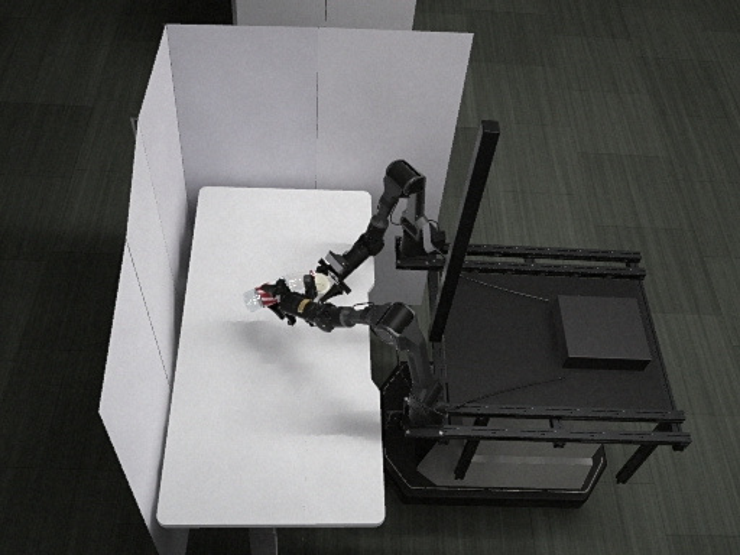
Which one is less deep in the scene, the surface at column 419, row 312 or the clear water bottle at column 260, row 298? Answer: the clear water bottle at column 260, row 298
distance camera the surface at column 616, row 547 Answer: 286 centimeters
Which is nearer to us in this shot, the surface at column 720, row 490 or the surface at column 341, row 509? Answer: the surface at column 341, row 509
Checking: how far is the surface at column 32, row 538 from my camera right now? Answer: 272 centimeters
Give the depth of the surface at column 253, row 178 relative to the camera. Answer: 275 centimeters
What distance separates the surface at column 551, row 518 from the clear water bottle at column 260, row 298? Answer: 145 centimeters
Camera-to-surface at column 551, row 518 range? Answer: 291 centimeters
